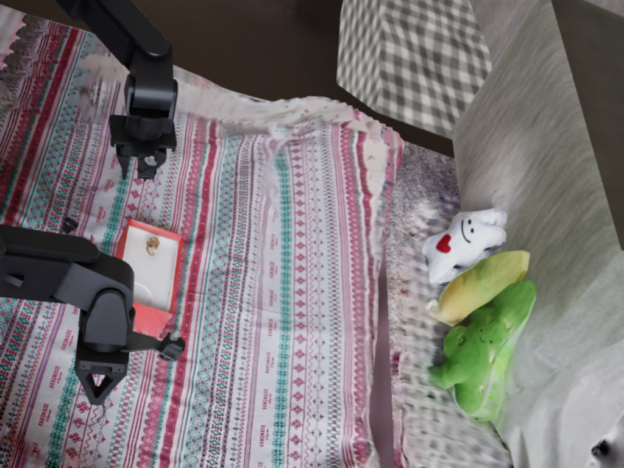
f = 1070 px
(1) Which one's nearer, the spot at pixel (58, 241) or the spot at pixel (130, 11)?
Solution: The spot at pixel (58, 241).
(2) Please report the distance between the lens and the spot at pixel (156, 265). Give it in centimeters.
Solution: Approximately 175 centimetres.
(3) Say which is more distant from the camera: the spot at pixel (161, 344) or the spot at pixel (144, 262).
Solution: The spot at pixel (144, 262).
